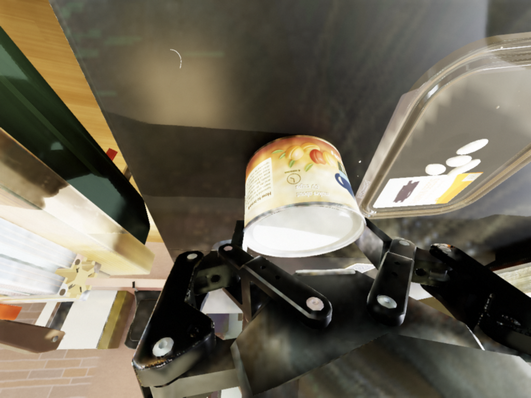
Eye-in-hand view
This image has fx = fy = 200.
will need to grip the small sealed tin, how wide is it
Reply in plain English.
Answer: Roughly 7.3 centimetres.
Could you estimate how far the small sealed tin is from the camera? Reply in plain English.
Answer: 12.7 centimetres, roughly.
